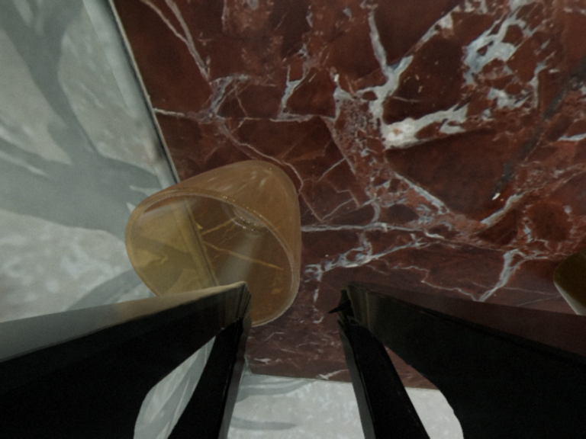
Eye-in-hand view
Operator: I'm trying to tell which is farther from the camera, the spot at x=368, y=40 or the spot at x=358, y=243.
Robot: The spot at x=358, y=243
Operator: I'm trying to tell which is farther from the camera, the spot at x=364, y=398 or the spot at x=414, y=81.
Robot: The spot at x=414, y=81
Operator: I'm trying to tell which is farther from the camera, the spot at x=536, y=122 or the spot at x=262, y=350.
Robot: The spot at x=262, y=350
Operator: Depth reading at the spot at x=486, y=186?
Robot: Approximately 15.5 centimetres
